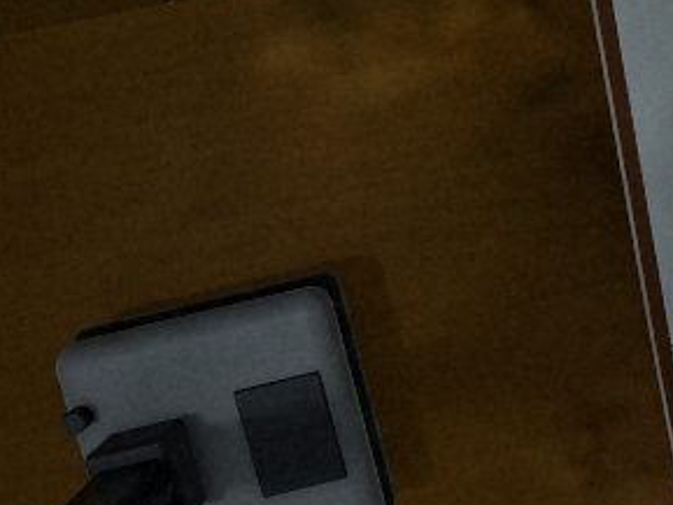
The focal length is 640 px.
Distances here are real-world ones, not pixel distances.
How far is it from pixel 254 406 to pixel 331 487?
0.200 m

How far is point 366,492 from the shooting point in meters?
1.201

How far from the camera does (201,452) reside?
1.224 meters

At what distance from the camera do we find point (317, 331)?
1.156m

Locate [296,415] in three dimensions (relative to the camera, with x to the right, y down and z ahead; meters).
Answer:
(-0.055, 0.278, 1.178)

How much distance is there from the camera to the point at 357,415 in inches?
47.18

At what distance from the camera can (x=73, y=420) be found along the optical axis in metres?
1.213

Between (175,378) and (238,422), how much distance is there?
130 millimetres

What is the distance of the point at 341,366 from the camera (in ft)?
3.864

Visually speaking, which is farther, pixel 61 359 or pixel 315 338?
pixel 61 359

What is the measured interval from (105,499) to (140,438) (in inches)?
5.10

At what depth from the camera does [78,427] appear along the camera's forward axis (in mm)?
1214

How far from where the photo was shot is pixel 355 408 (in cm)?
119.5

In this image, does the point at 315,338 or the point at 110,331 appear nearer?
the point at 315,338

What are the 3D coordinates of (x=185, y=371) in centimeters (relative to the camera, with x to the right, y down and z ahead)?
(-23.9, 19.7, 120.1)

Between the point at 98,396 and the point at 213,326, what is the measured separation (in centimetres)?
22.2

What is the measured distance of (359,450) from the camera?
1.194 m

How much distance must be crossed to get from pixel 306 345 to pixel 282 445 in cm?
18.0

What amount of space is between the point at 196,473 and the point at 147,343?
238mm

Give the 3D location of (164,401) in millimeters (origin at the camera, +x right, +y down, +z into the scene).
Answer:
(-274, 248, 1217)

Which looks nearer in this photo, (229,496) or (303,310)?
(303,310)
